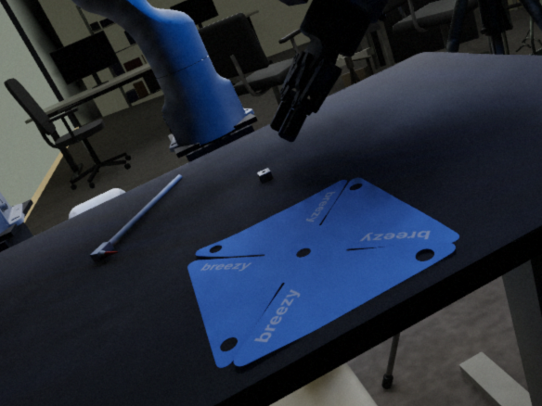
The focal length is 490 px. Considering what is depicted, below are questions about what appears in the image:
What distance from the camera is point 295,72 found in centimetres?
62.1

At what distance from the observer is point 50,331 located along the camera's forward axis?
503mm

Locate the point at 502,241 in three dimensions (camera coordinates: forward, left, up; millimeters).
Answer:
(350, -168, -28)

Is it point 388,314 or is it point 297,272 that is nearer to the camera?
point 388,314

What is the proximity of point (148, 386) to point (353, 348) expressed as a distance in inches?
6.05

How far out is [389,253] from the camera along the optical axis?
0.39m

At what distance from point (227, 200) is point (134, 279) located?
0.531 feet

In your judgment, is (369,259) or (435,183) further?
(435,183)

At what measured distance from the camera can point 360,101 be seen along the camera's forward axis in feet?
2.62

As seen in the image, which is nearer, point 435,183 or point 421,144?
point 435,183

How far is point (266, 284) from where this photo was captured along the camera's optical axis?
1.381ft

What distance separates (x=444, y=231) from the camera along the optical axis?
0.39m

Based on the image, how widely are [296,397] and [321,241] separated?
0.80 m

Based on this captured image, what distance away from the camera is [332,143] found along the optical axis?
0.67 metres

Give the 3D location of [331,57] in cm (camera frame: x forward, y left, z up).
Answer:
(57.4, -7.1, 17.0)

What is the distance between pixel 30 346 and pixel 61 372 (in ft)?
0.29

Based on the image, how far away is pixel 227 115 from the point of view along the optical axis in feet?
3.11
